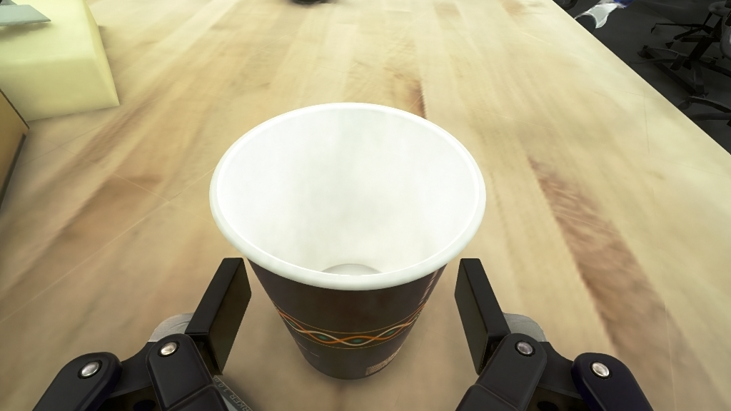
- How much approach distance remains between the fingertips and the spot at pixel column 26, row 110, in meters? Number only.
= 0.192
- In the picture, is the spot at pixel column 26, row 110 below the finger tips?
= no
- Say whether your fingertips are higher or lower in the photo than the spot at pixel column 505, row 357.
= higher
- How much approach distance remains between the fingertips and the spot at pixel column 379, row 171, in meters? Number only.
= 0.028
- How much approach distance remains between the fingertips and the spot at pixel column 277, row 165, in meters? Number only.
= 0.013
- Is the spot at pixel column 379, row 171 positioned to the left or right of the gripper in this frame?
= right
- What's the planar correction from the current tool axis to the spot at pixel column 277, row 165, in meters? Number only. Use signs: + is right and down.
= -0.031, -0.037
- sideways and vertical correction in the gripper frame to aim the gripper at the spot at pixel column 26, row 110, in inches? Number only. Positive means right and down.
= -11.8, -0.4
